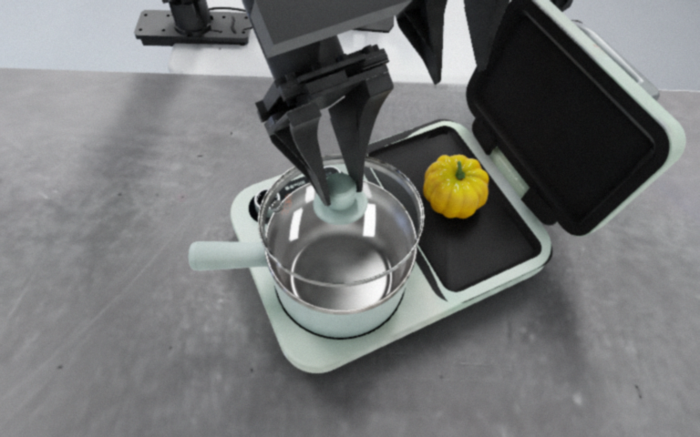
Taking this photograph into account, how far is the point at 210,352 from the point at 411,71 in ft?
1.83

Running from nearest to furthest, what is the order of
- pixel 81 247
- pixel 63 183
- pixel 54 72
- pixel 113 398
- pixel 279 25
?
pixel 279 25 < pixel 113 398 < pixel 81 247 < pixel 63 183 < pixel 54 72

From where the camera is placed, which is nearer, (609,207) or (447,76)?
(609,207)

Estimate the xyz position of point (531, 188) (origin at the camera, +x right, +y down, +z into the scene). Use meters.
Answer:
(0.227, -0.037, 0.588)

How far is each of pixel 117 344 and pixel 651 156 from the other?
617 mm

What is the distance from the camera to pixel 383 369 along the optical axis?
561 mm

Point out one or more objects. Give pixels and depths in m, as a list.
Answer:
- yellow pumpkin [468,185]: 0.575 m

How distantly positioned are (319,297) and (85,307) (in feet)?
0.98

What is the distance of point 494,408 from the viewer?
54.2cm

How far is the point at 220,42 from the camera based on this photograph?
83.5 centimetres

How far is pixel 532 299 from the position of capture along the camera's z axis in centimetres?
61.0

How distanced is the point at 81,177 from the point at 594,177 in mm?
683

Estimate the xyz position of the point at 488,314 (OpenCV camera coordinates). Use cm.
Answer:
(17.6, 12.2, 59.9)

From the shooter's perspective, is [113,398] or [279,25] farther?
[113,398]

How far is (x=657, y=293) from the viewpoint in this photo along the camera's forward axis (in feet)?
2.03

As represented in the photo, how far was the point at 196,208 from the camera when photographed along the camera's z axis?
2.191 ft

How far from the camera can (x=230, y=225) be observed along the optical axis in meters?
0.66

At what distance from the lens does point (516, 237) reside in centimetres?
60.4
